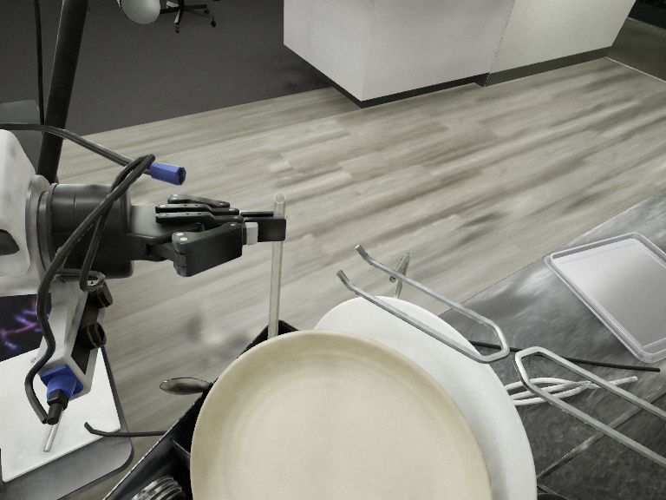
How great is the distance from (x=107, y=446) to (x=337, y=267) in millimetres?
1368

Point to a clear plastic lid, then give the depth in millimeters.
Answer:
[636, 277], 781 millimeters

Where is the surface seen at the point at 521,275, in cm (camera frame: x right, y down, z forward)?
(34.5, 4.7, 75.9)

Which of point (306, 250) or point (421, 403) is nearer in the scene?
point (421, 403)

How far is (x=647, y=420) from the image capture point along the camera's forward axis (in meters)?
0.581

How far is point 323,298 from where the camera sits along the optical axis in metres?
1.785

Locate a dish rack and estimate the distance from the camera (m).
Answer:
[583,417], 0.208 m

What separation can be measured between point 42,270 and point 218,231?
123 millimetres

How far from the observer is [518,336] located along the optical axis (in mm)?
663

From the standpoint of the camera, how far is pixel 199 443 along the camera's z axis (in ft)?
1.069

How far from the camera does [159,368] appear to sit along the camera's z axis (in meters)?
1.495

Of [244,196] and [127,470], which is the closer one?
[127,470]

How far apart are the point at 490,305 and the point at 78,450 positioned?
67.4 centimetres

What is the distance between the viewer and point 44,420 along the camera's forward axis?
252 mm

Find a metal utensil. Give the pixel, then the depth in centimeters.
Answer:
(186, 386), 37.1 centimeters

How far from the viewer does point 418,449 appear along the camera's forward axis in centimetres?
29.7

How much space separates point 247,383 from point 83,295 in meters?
0.162

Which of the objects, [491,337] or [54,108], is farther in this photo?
[491,337]

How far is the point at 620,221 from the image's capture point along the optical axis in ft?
2.955

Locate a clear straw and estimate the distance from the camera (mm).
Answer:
(275, 263), 391 mm

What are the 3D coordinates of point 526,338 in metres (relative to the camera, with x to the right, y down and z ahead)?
(0.309, 0.142, 0.661)
